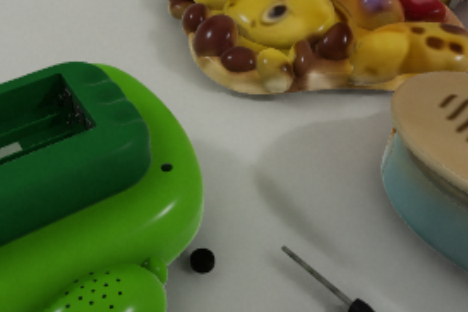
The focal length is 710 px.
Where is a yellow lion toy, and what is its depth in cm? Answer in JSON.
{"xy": [366, 9], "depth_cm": 35.0}
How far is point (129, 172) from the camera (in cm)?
23.4
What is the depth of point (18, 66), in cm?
35.1
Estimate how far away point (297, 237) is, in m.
0.273
